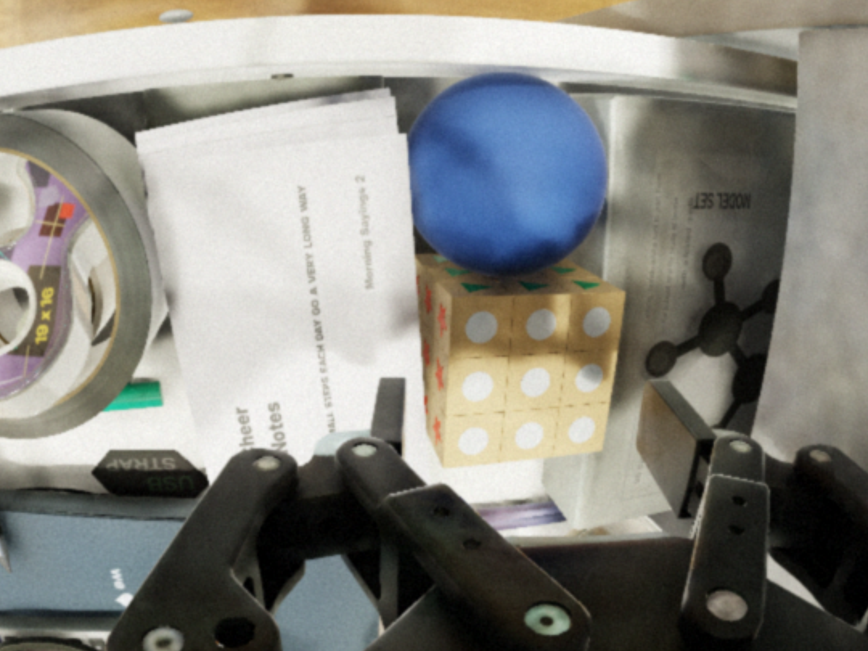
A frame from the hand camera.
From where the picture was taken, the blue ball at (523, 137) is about 6.3 in away.
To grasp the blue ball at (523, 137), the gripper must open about 2.3 in.
